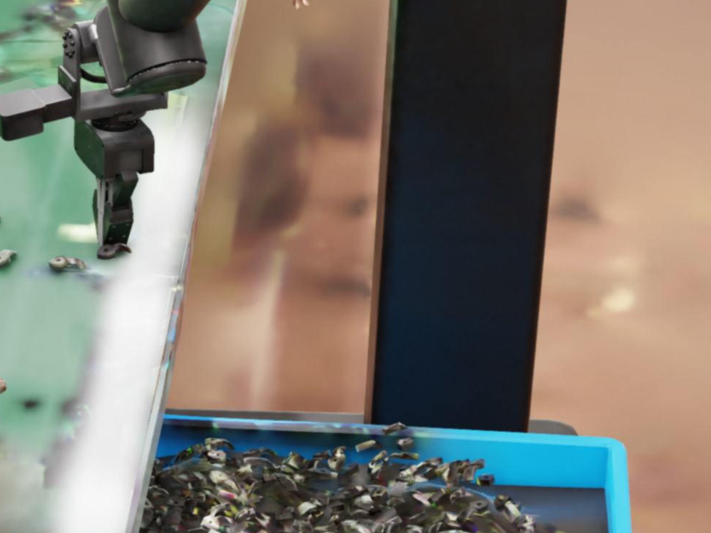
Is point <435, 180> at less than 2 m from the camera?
no

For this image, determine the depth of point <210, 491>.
roughly 3.11 m

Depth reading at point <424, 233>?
roughly 3.44 m

